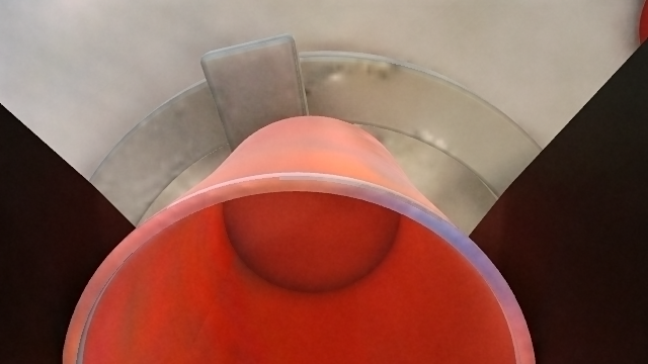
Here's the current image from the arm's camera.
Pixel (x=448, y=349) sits 0.074 m from the camera.
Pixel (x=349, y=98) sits 0.131 m from the camera.
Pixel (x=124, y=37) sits 0.136 m from the camera.
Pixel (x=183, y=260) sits 0.083 m from the camera.
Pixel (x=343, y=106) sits 0.131 m from the camera.
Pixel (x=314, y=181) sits 0.049 m from the camera.
